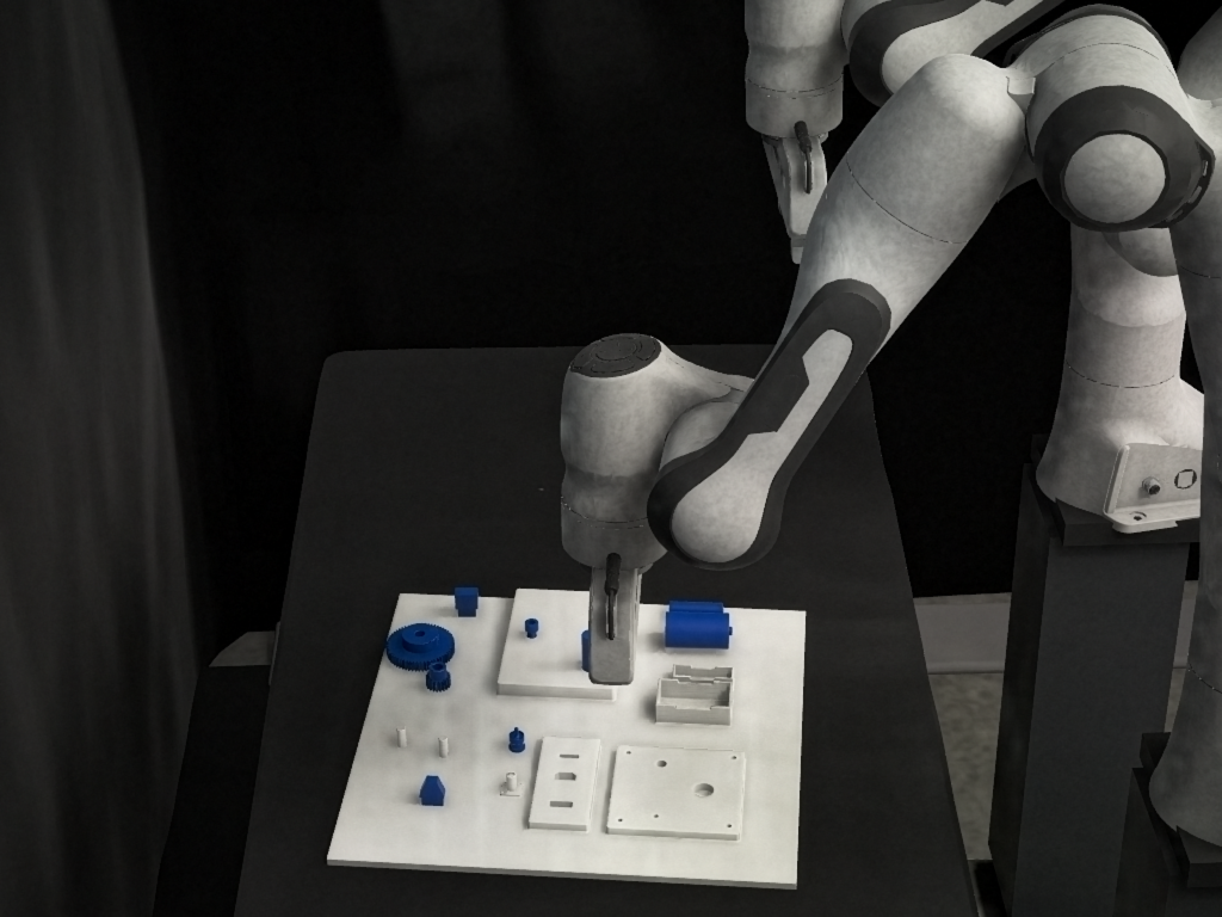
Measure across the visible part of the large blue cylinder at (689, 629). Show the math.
True size ≈ 6.3 cm
Opposite edges: (664, 629), (732, 631)
Size in pixels = √((732 - 664)² + (631 - 629)²) = 68 px
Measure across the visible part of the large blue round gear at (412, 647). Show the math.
True size ≈ 6.2 cm
Opposite edges: (386, 647), (454, 647)
Size in pixels = 454 - 386 = 68 px
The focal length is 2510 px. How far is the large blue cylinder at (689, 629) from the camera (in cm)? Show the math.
Distance = focal length × true size / size in pixels = 2510 × 6.3 / 68 = 232.5 cm
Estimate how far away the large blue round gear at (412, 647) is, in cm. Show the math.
Distance = focal length × true size / size in pixels = 2510 × 6.2 / 68 = 228.9 cm
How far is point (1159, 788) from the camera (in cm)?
208.2
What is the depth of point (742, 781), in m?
2.125
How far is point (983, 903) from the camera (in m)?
2.770
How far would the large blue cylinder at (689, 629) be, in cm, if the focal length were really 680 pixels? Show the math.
Distance = focal length × true size / size in pixels = 680 × 6.3 / 68 = 63.0 cm
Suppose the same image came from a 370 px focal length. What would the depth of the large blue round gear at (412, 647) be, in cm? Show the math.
Distance = focal length × true size / size in pixels = 370 × 6.2 / 68 = 33.7 cm
